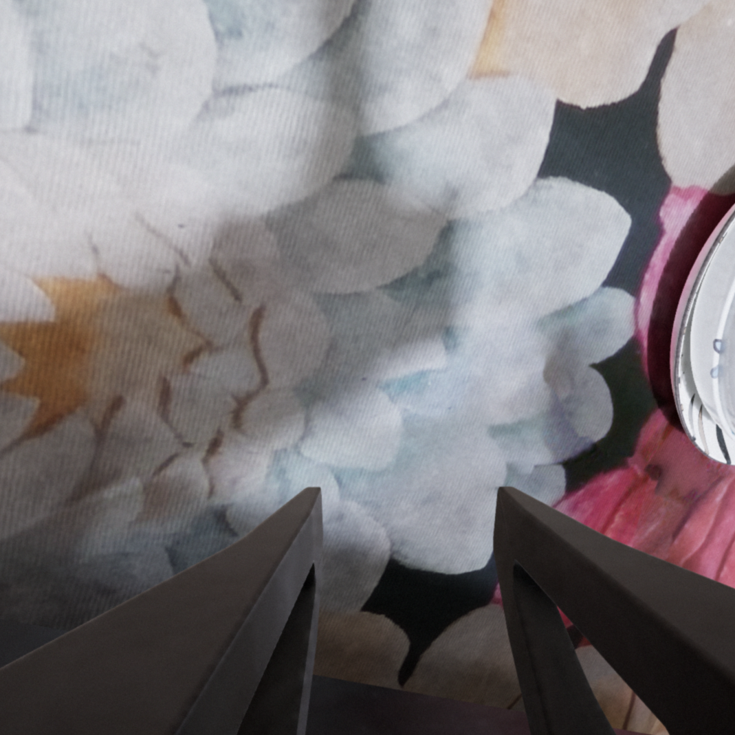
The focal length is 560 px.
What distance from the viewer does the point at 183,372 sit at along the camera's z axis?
0.230 metres

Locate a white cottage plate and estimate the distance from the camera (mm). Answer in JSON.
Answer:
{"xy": [724, 271], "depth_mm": 279}

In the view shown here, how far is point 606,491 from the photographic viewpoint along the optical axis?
0.361 m

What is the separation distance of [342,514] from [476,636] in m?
0.146

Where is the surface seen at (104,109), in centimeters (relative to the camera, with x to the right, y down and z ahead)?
(-8.9, -8.8, 18.9)

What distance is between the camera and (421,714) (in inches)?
10.80

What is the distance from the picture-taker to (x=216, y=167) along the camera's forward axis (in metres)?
0.209

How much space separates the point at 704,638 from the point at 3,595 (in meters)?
0.267

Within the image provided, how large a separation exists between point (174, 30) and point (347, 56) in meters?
0.063

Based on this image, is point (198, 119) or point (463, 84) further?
point (463, 84)

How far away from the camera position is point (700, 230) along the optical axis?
0.315 metres

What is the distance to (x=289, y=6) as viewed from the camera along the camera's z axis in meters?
0.200

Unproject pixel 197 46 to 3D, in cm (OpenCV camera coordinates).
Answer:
(-5.9, -11.2, 19.3)

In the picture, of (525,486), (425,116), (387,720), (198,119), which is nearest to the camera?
(198,119)

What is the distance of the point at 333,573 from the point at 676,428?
0.790ft

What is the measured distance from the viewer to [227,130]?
206 millimetres

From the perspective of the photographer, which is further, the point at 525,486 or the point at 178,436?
the point at 525,486

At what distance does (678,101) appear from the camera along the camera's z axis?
27.9 cm
